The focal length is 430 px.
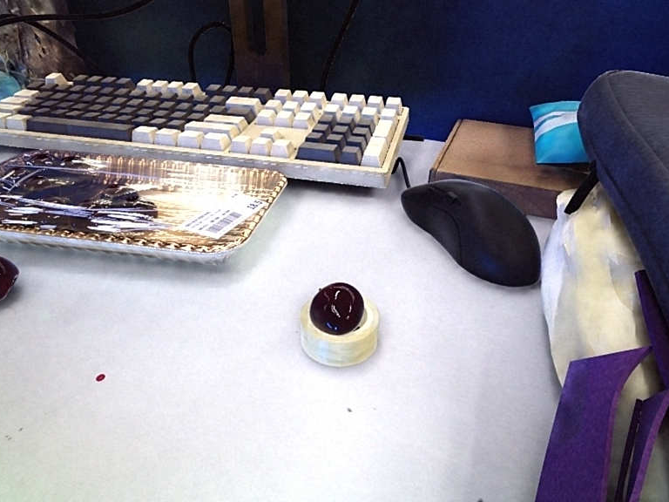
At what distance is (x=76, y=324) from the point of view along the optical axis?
24.2 cm

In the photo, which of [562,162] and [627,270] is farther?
[562,162]

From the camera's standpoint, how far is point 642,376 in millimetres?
156

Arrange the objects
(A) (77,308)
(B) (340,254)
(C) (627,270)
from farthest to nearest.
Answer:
1. (B) (340,254)
2. (A) (77,308)
3. (C) (627,270)

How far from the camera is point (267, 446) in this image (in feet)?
0.593

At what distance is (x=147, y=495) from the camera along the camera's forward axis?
0.538 feet

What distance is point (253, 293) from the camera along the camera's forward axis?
267 millimetres

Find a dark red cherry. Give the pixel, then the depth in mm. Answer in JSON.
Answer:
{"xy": [332, 313], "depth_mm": 208}

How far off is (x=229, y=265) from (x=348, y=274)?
8.0cm

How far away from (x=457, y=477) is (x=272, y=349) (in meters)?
0.107

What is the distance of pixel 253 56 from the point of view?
0.502 metres

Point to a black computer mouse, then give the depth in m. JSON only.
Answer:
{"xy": [500, 243], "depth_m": 0.267}

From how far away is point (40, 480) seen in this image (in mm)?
169

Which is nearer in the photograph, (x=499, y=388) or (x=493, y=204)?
(x=499, y=388)

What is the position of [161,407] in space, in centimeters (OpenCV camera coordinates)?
(-7.7, 7.0, 19.7)

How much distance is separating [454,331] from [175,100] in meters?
0.390

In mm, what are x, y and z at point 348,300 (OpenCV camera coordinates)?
(7, 24, 210)

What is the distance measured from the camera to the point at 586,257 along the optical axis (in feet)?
0.671
